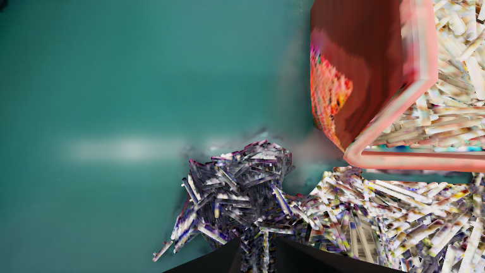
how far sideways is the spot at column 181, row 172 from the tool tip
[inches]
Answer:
Left: 1.9 in
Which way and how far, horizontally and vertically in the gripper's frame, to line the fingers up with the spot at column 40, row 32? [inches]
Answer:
Left: 6.3 in; up: 5.5 in
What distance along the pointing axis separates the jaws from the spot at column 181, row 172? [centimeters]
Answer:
1.8 cm
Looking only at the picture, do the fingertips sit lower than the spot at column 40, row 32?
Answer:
Yes
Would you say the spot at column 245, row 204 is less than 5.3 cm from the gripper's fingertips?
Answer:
Yes
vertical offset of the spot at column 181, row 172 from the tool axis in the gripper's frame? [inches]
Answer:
Up: 1.4 in
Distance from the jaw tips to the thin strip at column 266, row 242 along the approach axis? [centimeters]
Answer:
0.9 cm
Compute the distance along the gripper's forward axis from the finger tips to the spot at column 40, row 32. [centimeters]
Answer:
1.9 cm
